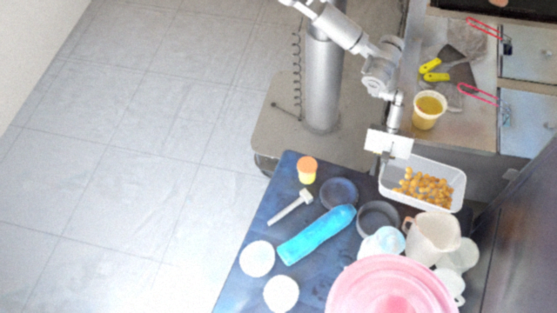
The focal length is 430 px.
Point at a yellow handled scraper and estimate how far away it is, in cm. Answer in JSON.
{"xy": [450, 53], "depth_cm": 169.7}
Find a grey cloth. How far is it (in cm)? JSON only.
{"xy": [467, 39], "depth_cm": 173.3}
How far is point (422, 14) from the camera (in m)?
1.804
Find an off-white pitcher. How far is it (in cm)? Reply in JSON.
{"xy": [425, 243], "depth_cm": 129.6}
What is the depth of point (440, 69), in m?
1.662
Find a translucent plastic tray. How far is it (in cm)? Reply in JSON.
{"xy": [398, 171], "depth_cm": 159.1}
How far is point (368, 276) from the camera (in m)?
1.105
